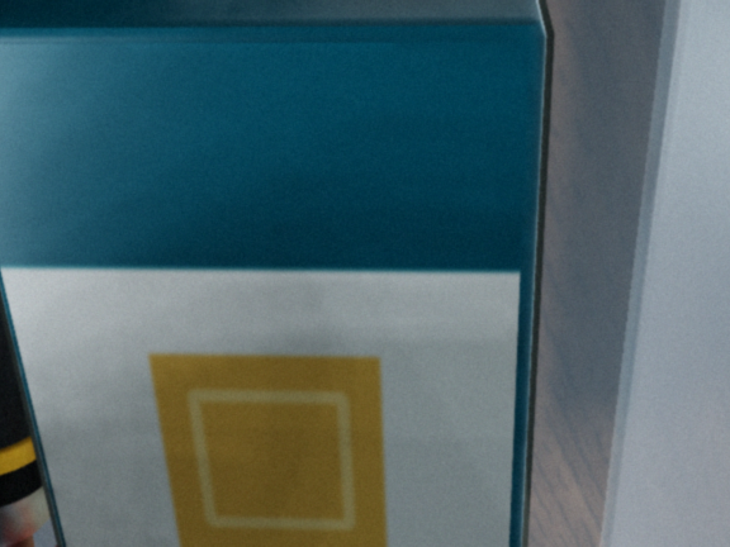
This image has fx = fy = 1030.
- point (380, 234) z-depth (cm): 3.6
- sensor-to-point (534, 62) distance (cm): 3.3
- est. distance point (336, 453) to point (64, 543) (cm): 1.3
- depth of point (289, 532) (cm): 4.4
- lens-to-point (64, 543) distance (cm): 4.5
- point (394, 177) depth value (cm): 3.5
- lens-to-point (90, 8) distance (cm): 3.6
